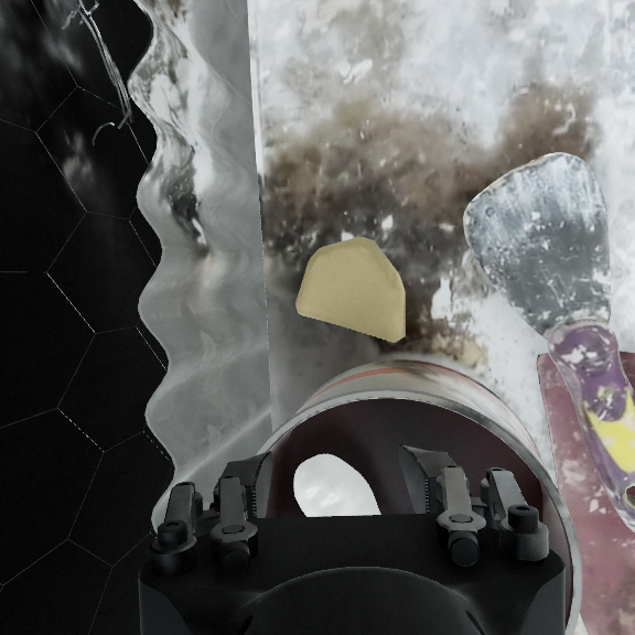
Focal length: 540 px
forward reach from fingertips to the purple handled putty knife located at <557, 200>: 6.1 cm
the purple handled putty knife located at <557, 200> left/right of gripper: Right
lateral and vertical end effector move to the tan sponge located at <347, 272>: Right by 0.8 cm, up by 8.1 cm
forward distance from the fingertips along the approach axis to the tan sponge located at <347, 272>: 6.3 cm
end effector centering move for the spot at pixel <325, 286>: Left by 0.4 cm, up by 7.4 cm
EE-frame vertical error the purple handled putty knife located at <557, 200>: Up by 11.9 cm
approach-axis distance from the fingertips to the spot at pixel <325, 286>: 6.5 cm
